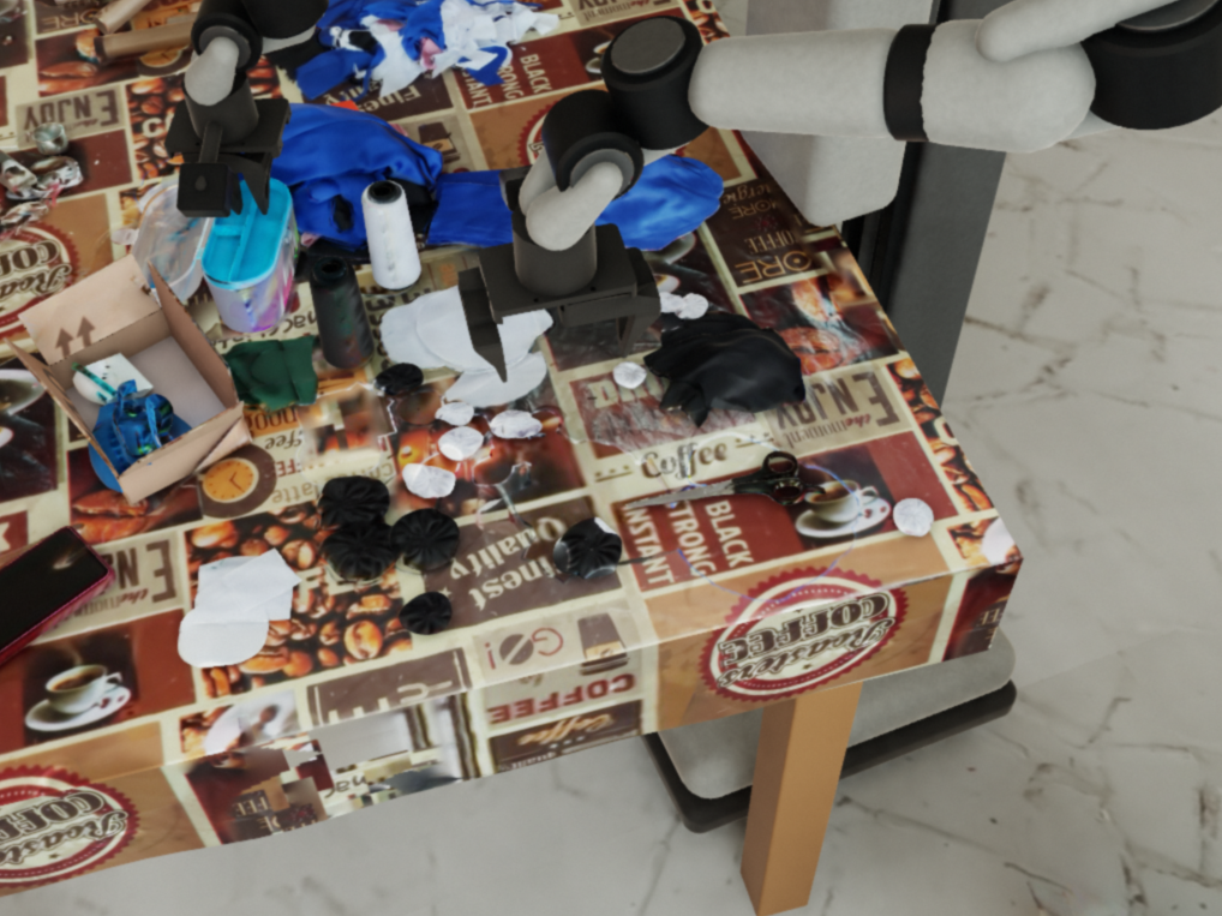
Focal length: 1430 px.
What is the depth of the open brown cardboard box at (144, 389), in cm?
128.4
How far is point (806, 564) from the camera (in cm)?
113.7
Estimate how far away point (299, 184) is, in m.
1.39
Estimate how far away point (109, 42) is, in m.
1.59
